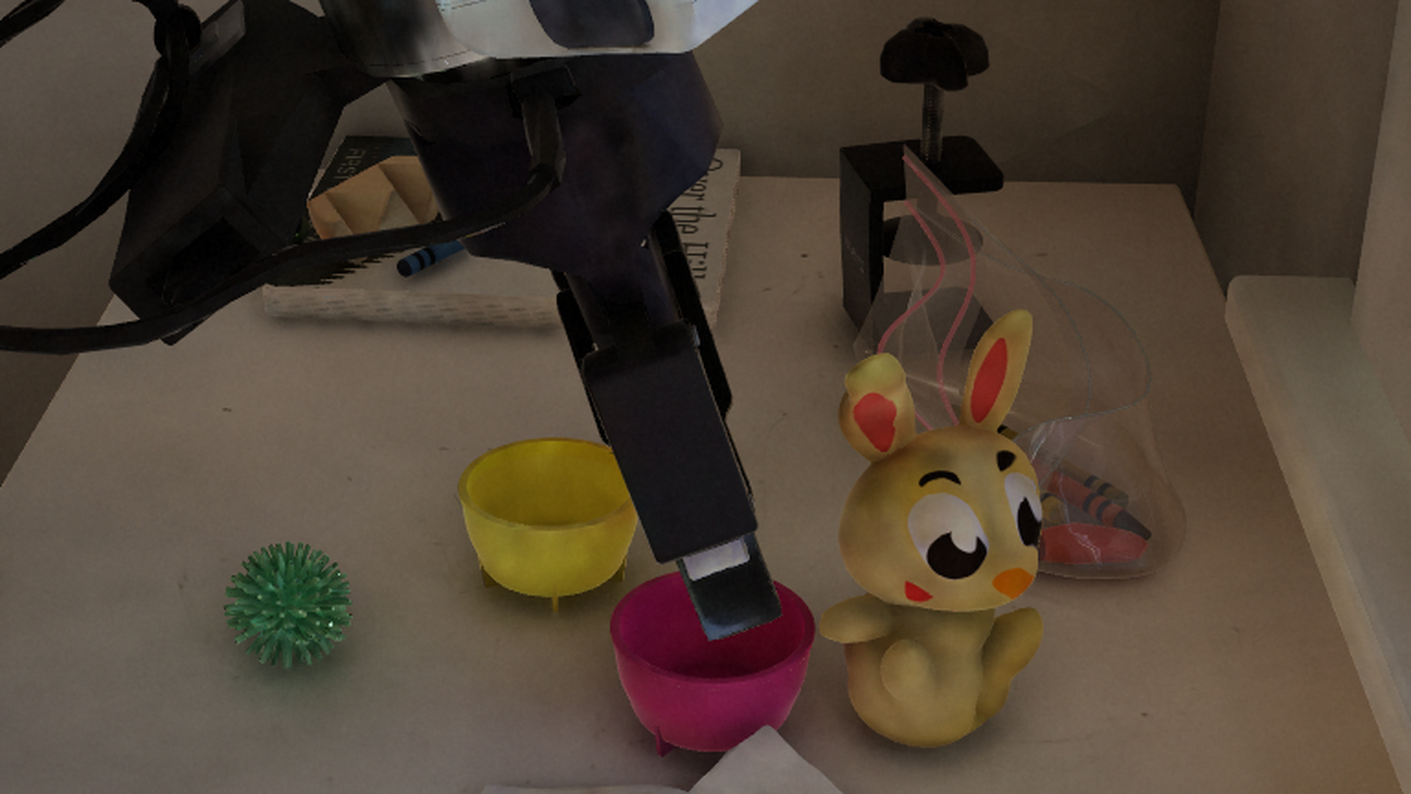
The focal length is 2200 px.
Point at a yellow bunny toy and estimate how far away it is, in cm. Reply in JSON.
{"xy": [912, 636], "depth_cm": 61.8}
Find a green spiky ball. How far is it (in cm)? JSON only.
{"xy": [307, 605], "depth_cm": 66.1}
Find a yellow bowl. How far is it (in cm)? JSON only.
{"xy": [535, 543], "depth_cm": 68.5}
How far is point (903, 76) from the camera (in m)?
0.822
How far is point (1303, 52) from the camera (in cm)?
82.9
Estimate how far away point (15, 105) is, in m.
1.015
